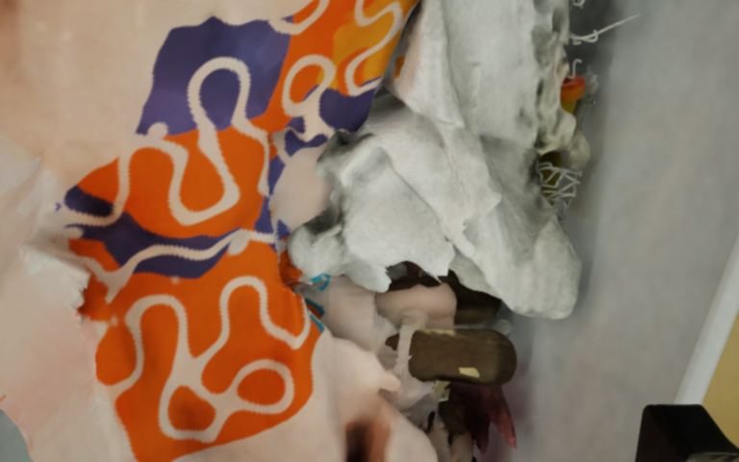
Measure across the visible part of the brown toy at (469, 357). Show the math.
Actual size ~ 4.5 cm
Endpoints: (408, 355), (516, 359)
Apparent size = sqrt((516 - 408)**2 + (359 - 355)**2) = 108 px
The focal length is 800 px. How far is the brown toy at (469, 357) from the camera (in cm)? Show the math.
Depth = focal length * actual size / apparent size = 800 * 4.5 / 108 = 33.3 cm
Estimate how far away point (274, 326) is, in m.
0.27
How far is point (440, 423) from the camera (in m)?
0.34
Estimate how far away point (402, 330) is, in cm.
31.4
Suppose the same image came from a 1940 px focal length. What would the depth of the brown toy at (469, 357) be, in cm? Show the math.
Depth = focal length * actual size / apparent size = 1940 * 4.5 / 108 = 80.8 cm
